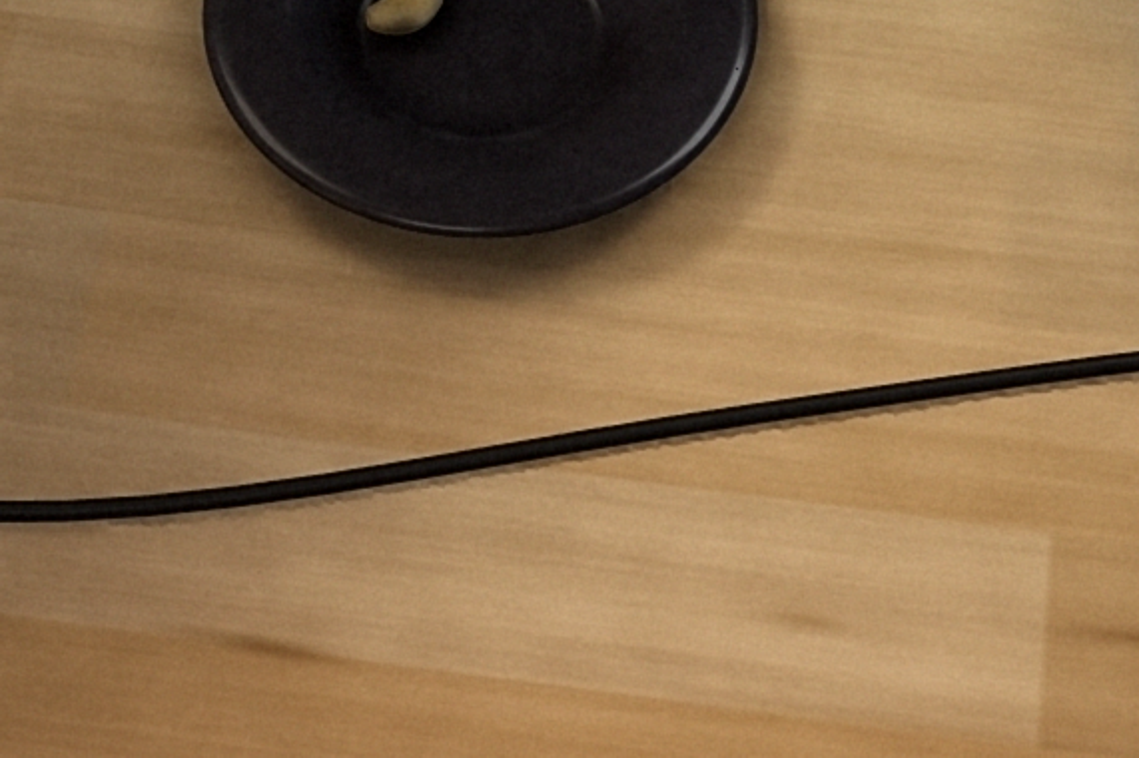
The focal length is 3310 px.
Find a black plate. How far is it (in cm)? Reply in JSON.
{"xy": [489, 108], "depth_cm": 66.7}
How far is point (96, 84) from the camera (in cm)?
67.3
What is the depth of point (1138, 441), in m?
0.642
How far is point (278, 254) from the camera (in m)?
0.654
